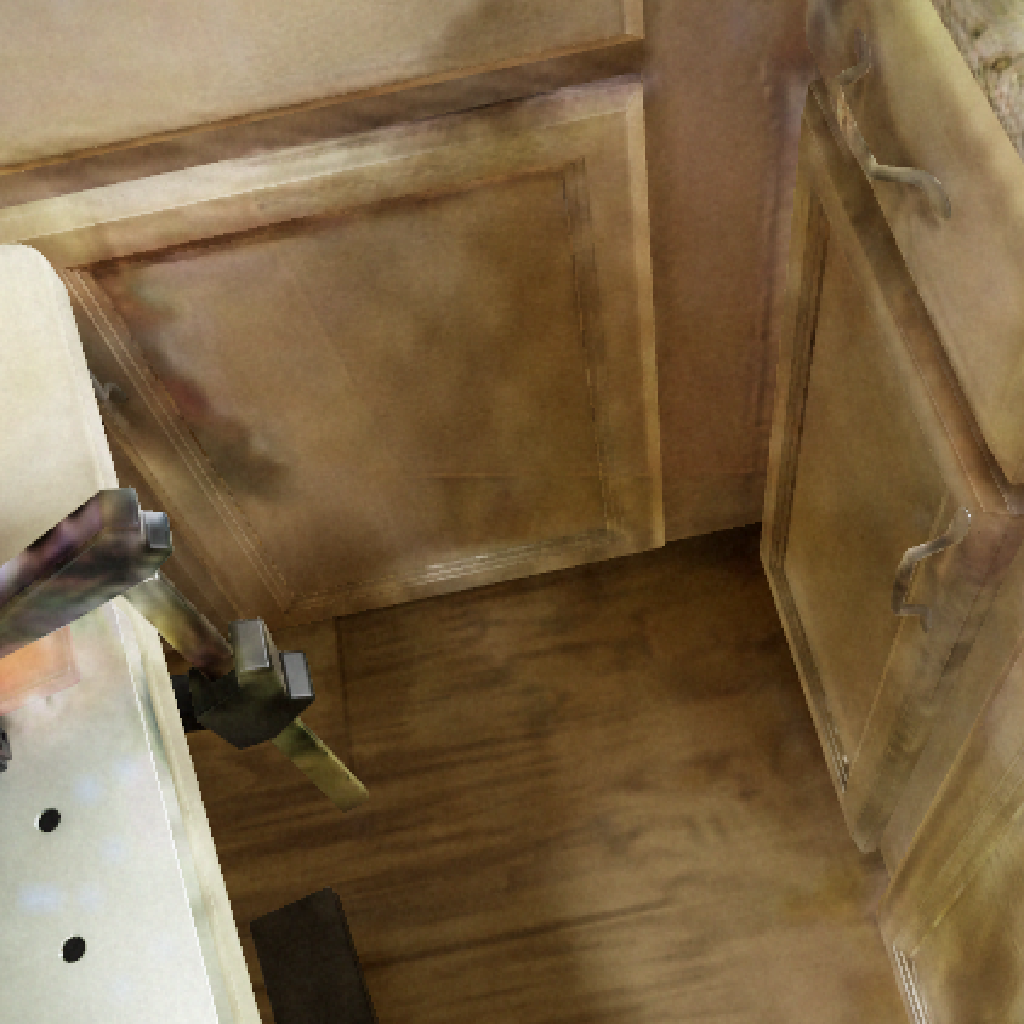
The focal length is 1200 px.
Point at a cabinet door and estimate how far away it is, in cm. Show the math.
Position in the image: (323, 302)
Opposite edges: (107, 426), (652, 308)
Size in the image = √((652 - 107)² + (426 - 308)²) = 558 px
Physical size ≈ 41.5 cm
Distance = focal length · physical size / size in the image = 1200 · 41.5 / 558 = 89.2 cm
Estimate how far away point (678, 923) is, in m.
1.133
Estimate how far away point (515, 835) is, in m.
1.193
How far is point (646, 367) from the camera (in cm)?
95.6
